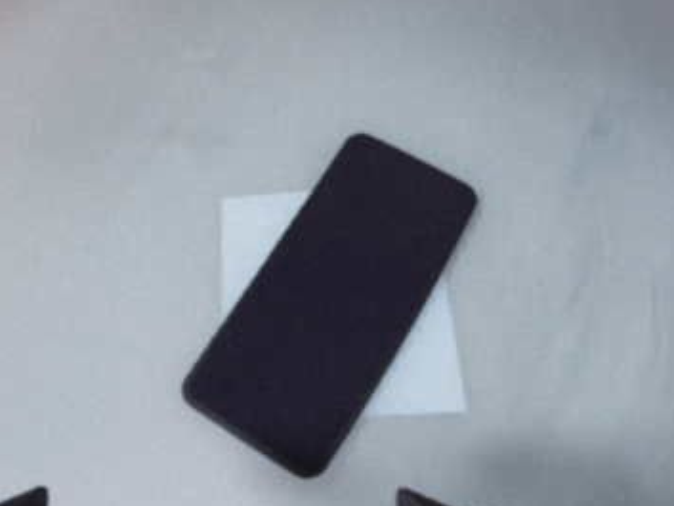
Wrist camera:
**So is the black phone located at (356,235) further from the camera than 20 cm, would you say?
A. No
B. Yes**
B

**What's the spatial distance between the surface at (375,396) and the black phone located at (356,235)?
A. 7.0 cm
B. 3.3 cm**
A

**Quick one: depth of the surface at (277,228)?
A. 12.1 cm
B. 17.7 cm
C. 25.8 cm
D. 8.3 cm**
C

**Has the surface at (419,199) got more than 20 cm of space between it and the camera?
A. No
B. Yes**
B

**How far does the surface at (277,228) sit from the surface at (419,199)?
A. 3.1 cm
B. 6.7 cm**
B

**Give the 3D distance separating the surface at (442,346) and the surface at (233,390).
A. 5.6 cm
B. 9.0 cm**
B

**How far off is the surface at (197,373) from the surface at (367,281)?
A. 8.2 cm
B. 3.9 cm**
A

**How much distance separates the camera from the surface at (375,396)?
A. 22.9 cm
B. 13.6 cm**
A

